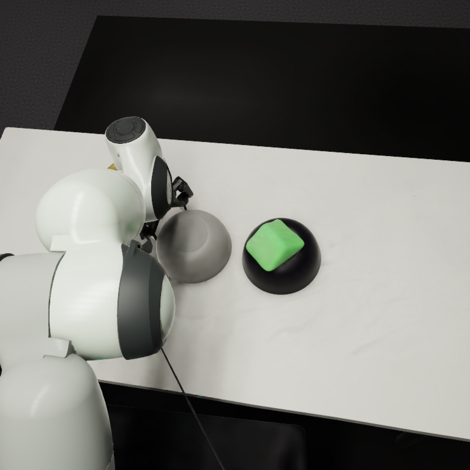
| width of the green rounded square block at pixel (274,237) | 0.09 m |
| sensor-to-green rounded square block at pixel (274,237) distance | 1.05 m |
